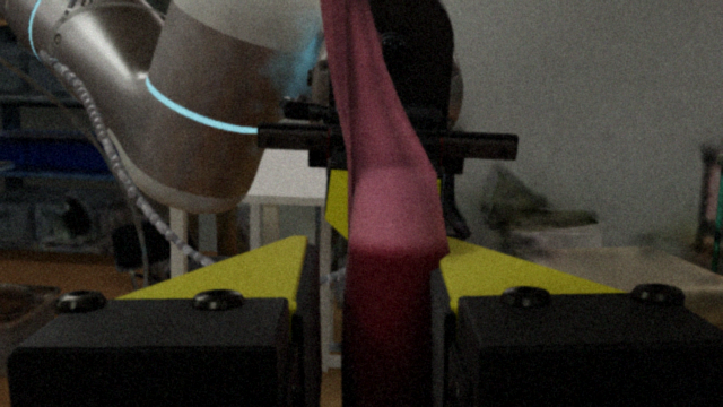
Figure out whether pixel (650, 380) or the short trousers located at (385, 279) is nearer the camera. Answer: Pixel (650, 380)
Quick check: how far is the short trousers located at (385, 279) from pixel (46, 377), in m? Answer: Roughly 0.040 m
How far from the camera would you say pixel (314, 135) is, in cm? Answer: Roughly 44.8 cm
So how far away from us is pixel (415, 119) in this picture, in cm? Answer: Roughly 45.4 cm
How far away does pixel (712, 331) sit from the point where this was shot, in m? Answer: Roughly 0.067 m
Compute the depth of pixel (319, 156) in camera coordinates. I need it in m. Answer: Roughly 0.463 m
